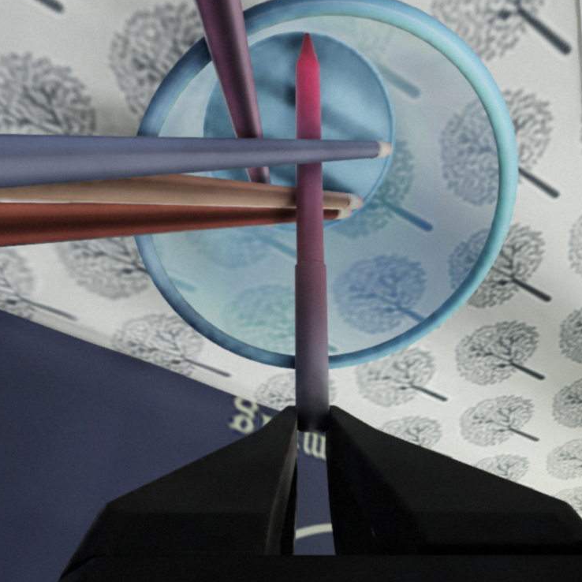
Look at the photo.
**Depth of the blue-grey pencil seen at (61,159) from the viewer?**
Estimated at 5.7 cm.

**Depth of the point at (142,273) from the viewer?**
Estimated at 20.9 cm.

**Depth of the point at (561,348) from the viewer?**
Estimated at 24.9 cm.

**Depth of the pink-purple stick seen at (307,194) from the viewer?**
Estimated at 12.8 cm.

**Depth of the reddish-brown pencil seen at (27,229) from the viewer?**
Estimated at 6.6 cm.

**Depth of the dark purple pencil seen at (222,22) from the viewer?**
Estimated at 6.2 cm.

